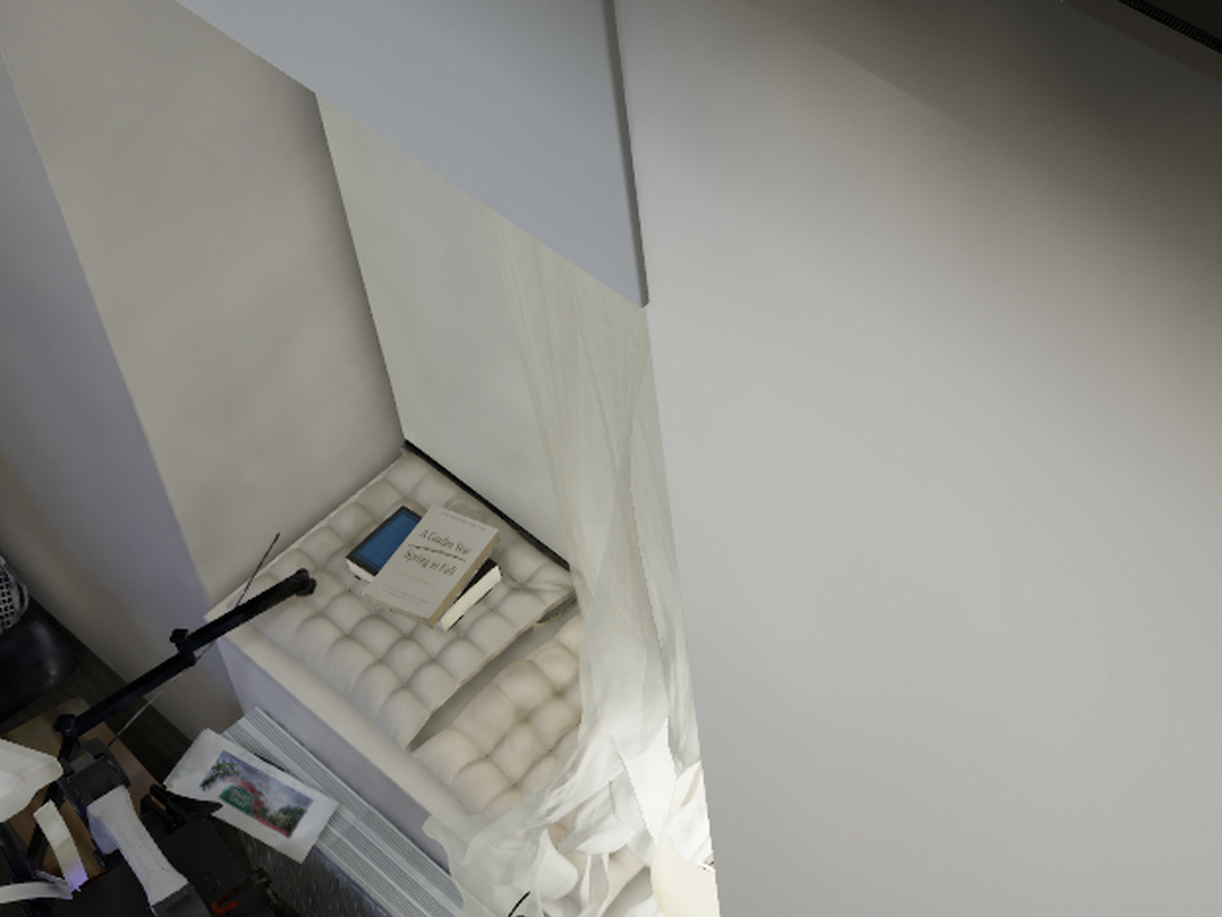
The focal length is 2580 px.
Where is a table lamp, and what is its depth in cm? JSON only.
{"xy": [696, 898], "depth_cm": 359.0}
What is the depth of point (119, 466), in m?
4.255
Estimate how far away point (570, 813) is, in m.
3.971
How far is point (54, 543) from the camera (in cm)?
496.1
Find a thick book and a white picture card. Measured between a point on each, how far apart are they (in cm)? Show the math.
Thick book: at (424, 588), depth ≈ 418.6 cm
White picture card: at (271, 791), depth ≈ 437.9 cm
Difference in the image plane ≈ 43.6 cm
Depth difference = 437.9 - 418.6 = 19.3 cm
Straight-line distance = √(difference in the image plane² + depth difference²) = √(43.6² + 19.3²) = 47.7 cm
